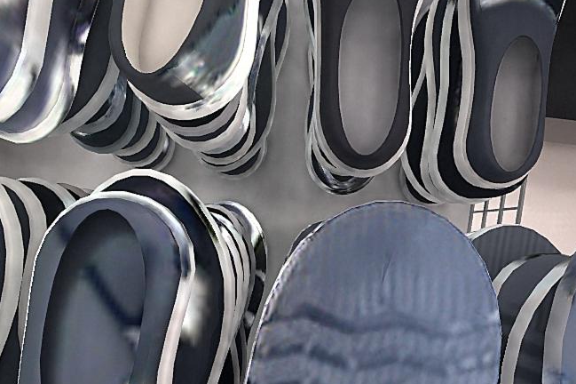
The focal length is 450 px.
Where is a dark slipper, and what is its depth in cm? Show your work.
Location: (83, 281)
Edge pixels: (22, 346), (176, 350)
Span in pixels = sqrt((176 - 22)^2 + (350 - 346)^2) = 154 px
True span ≈ 7.0 cm
Depth = focal length * true span / span in pixels = 450 * 7.0 / 154 = 20.5 cm
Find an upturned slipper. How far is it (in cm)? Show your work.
Location: (390, 344)
Edge pixels: (251, 351), (500, 351)
Span in pixels = 500 - 251 = 249 px
True span ≈ 11.0 cm
Depth = focal length * true span / span in pixels = 450 * 11.0 / 249 = 19.9 cm
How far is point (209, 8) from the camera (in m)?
0.237
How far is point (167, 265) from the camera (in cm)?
20.6
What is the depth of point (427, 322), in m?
0.200
